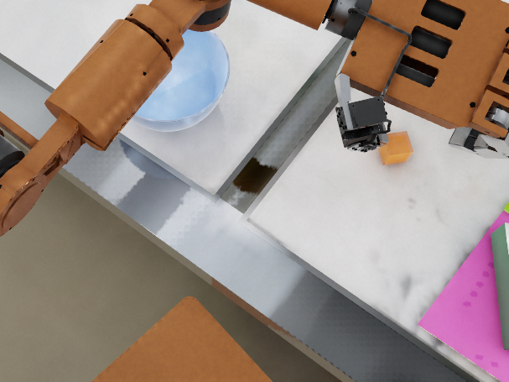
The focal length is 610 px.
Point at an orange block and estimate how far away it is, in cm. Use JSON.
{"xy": [396, 146], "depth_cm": 71.7}
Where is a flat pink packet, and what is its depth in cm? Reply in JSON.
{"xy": [475, 327], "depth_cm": 65.5}
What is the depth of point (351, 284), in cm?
68.1
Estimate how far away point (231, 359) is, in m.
0.700
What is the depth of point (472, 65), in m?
0.549
